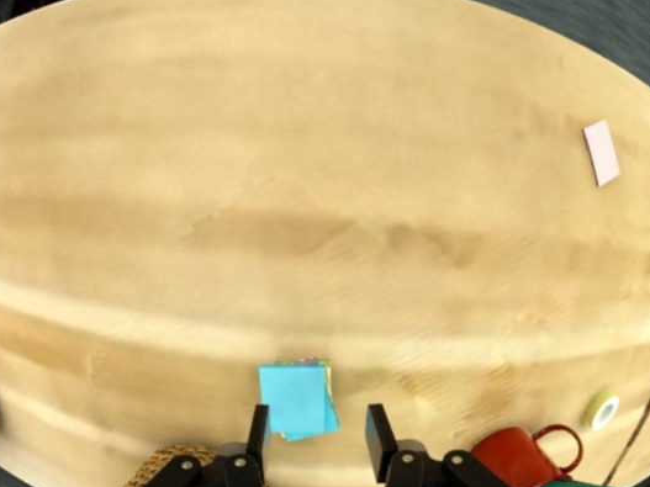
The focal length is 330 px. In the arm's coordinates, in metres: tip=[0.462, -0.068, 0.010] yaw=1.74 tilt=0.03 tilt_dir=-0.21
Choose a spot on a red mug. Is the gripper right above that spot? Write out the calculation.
Red mug: pixel (502, 453)
Spot straight below the gripper: (317, 381)
Gap right in the image ≈ 0.159 m
Gap up in the image ≈ -0.097 m
Image right, in the arm's axes = (cos(yaw), sin(yaw)) = (cos(1.74), sin(1.74)) = (-0.168, 0.986)
Image up, in the arm's axes = (-sin(yaw), cos(yaw)) = (-0.986, -0.168)
Move = gap right × image right + gap up × image up = 0.159 × (-0.168, 0.986) + (-0.097) × (-0.986, -0.168) = (0.069, 0.173) m
Goal = tip + move = (0.462, -0.068) + (0.069, 0.173) = (0.531, 0.105) m
Length of the move = √(0.069² + 0.173²) = 0.186 m
Lined up (within 0.02 m)? 0.186 ≥ 0.02, so no
